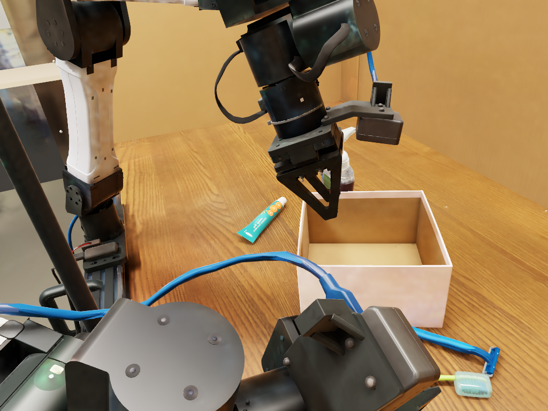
the blue razor located at <447, 340> distance from viewpoint ... 49 centimeters
